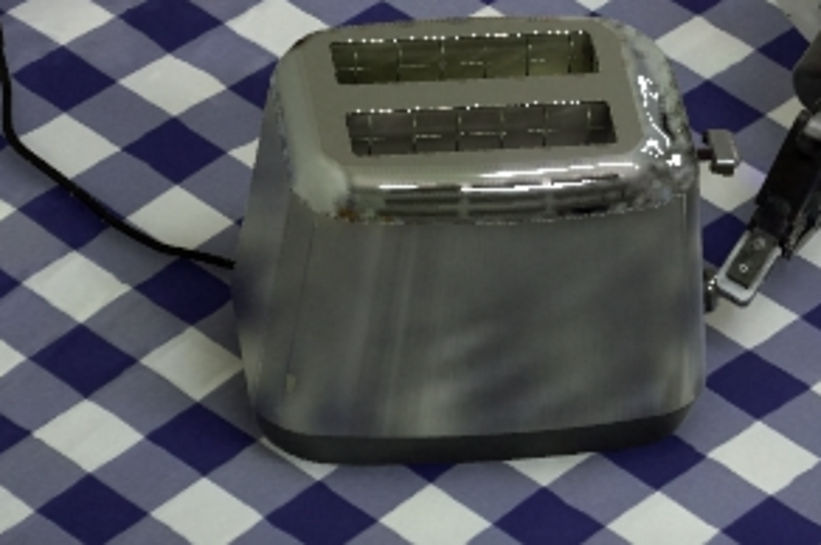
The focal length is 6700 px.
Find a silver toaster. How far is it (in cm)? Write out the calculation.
Pixel: (532, 285)
Opposite edges: (239, 241), (702, 241)
Size in pixels = 702 − 239 = 463 px
Actual size ≈ 24.7 cm
Depth = focal length × actual size / size in pixels = 6700 × 24.7 / 463 = 357.4 cm
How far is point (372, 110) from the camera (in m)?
3.445
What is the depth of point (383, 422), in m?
3.485
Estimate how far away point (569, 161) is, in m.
3.427
